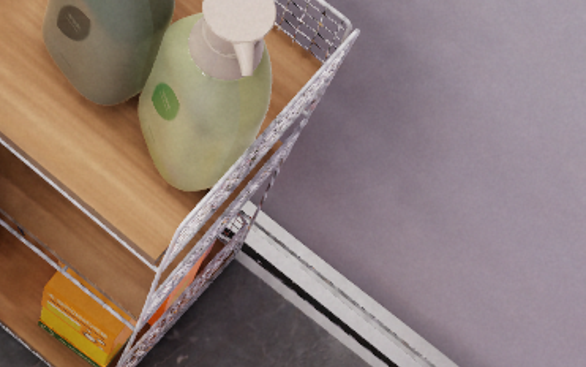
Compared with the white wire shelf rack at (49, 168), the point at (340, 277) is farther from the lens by 501 millimeters.
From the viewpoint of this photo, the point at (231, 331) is 1385 millimeters away.
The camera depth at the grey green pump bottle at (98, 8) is 884 millimeters.
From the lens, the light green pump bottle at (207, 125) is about 885 millimeters away.
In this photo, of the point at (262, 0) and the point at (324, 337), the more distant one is the point at (324, 337).
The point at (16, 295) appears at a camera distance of 1343 millimeters.
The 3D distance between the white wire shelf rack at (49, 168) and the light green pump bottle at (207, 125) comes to 138 millimeters.
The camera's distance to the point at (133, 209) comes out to 970 millimeters.
